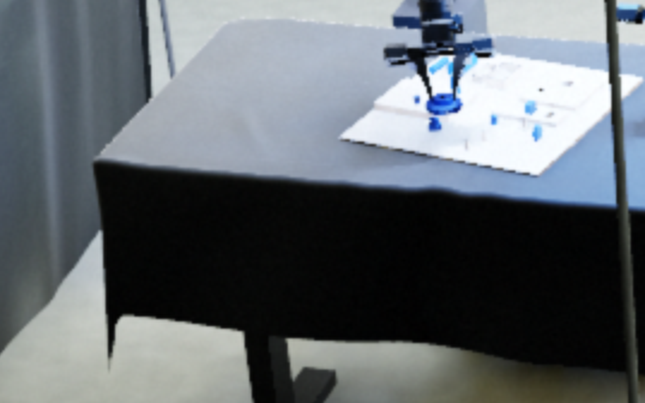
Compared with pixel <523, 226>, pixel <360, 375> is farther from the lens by 98cm.
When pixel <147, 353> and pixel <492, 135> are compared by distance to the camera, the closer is pixel <492, 135>.
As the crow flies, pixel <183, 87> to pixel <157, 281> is 39cm.
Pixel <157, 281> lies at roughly 439cm from the camera.
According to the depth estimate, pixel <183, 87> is 456cm from the camera.
